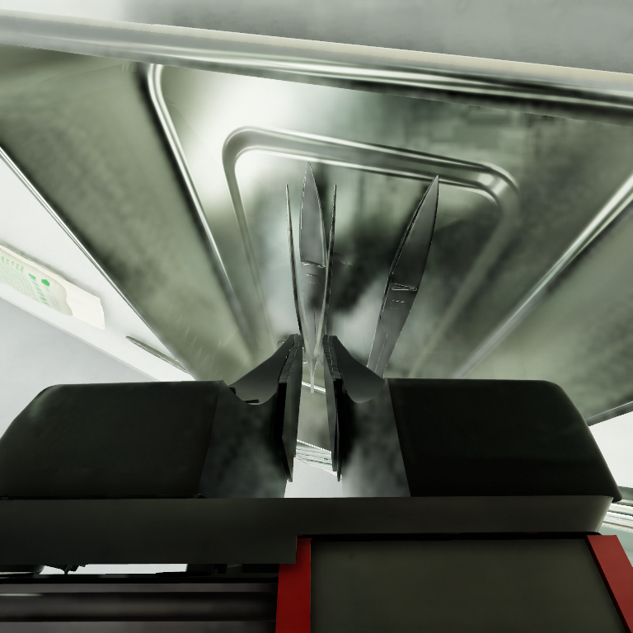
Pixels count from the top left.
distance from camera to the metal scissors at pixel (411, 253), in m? 0.099 meters
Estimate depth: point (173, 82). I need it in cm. 8.7 centimeters
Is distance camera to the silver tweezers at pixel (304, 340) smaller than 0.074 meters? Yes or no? no
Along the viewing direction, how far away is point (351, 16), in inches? 2.6 inches
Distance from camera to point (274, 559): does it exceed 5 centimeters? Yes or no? no
